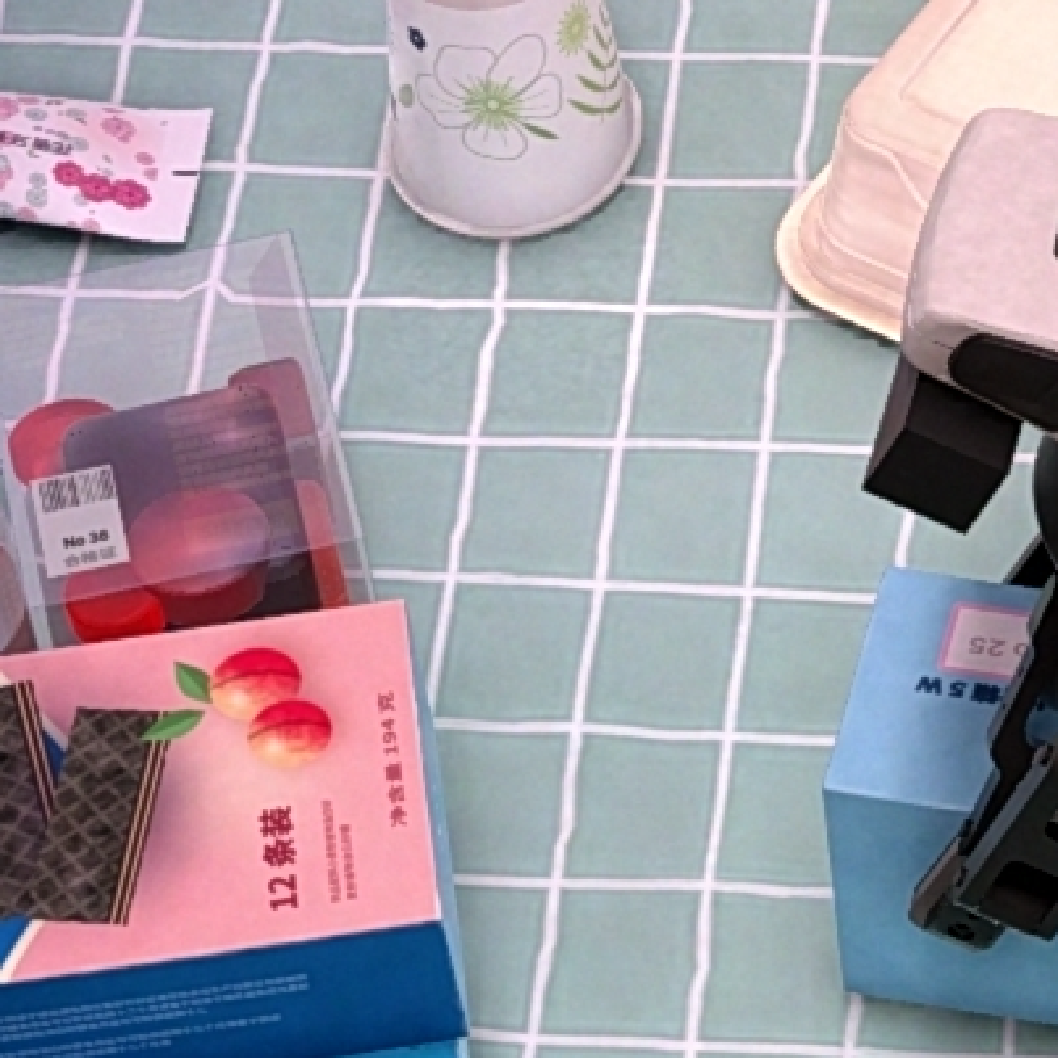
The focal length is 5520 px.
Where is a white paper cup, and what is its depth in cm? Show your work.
Location: (465, 95)
Opposite edges: (388, 119), (643, 119)
Apparent size = 643 - 388 = 255 px
Physical size ≈ 7.2 cm
Depth = focal length × physical size / apparent size = 5520 × 7.2 / 255 = 155.9 cm
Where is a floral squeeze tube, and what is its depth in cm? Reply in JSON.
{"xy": [93, 174], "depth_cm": 152.4}
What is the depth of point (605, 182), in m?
1.53
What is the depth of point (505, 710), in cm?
142.2
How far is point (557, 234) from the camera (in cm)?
152.3
